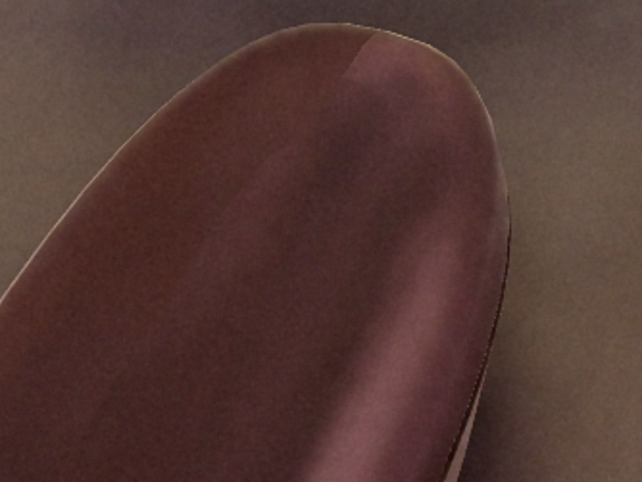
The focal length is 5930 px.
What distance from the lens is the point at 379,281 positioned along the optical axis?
1.963 feet

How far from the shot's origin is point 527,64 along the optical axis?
666 mm

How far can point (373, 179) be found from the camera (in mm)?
606

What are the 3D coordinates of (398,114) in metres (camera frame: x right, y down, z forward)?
(0.008, -0.013, 0.611)

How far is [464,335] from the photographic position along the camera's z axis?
0.60 metres

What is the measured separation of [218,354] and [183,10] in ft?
0.31

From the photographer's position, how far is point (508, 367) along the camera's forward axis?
641mm

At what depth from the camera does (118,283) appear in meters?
0.60

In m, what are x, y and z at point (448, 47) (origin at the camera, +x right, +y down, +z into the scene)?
(0.014, -0.022, 0.670)

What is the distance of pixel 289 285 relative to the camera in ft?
1.97

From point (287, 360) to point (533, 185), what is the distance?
2.76 inches

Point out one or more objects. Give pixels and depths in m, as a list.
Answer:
- brown glasses case [164, 438]: 0.589 m

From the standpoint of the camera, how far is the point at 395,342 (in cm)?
59.5
